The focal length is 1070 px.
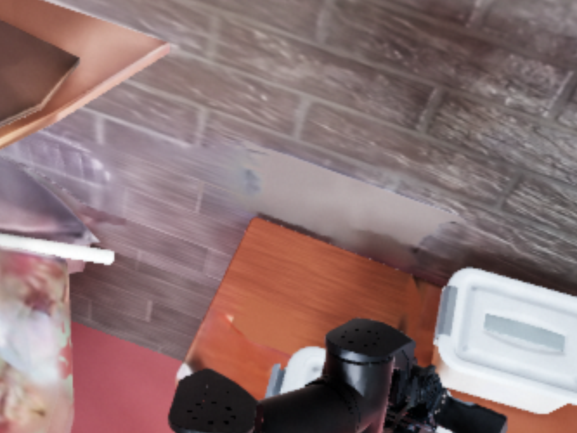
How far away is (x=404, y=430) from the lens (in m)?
1.31

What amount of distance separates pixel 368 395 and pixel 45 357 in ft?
2.58

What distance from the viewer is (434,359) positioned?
167.4cm

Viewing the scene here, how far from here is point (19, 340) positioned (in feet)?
5.80

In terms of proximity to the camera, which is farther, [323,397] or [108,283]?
[108,283]

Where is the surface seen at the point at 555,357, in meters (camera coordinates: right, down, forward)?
(0.393, 0.208, 1.589)

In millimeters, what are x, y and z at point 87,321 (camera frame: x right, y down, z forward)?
(-453, 237, 2398)

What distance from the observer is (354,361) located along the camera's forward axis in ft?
3.73

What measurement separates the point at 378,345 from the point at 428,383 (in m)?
0.11

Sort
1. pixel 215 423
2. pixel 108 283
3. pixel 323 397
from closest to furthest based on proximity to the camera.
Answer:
pixel 215 423, pixel 323 397, pixel 108 283

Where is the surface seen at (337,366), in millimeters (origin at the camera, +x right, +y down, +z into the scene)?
(52, 161, 1148)

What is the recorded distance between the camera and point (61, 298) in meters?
1.82

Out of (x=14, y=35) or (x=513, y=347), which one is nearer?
(x=14, y=35)

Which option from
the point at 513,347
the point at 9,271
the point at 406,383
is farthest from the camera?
the point at 9,271

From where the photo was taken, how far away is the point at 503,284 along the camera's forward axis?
1.64m

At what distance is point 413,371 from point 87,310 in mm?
1263

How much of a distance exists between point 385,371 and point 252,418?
21.7 cm

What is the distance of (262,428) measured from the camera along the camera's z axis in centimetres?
105.2

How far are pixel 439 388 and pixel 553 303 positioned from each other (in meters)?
0.44

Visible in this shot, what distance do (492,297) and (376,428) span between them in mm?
506

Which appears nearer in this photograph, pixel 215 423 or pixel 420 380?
pixel 215 423

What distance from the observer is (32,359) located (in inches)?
69.13

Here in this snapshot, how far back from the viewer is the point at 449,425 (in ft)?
4.11
